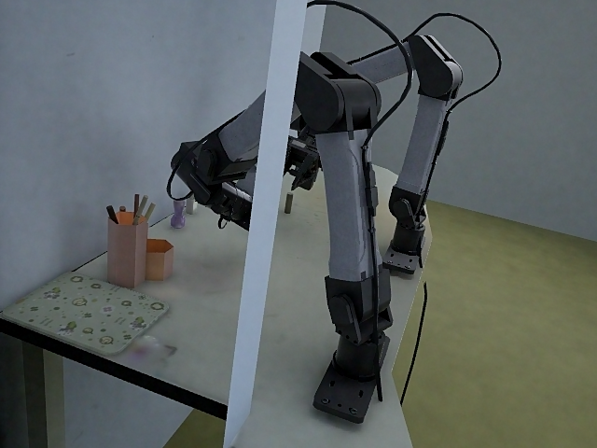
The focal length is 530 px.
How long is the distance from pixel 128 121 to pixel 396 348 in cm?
61.8

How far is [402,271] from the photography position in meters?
1.084

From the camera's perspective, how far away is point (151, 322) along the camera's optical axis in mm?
816

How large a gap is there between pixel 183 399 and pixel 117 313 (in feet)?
0.644

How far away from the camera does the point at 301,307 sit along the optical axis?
3.046 ft

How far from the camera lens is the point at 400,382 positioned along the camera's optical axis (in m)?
1.952

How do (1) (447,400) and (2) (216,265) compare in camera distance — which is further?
(1) (447,400)

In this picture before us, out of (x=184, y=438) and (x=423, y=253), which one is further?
(x=184, y=438)

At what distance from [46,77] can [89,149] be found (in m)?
0.154

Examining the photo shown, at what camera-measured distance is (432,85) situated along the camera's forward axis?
1.002 metres

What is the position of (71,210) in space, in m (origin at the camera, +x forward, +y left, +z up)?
(0.884, 0.378, 0.023)

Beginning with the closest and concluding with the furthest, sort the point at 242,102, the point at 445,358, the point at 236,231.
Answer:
the point at 236,231 < the point at 242,102 < the point at 445,358

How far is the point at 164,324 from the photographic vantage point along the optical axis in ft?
2.706

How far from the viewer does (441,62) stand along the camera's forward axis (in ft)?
3.221

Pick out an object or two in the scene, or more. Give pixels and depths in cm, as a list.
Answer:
- green patterned slab [68,306]: 81.9 cm

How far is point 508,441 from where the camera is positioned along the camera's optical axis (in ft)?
5.748

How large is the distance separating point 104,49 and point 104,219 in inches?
11.84

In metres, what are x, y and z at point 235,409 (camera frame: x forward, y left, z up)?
(0.612, 0.073, -0.213)
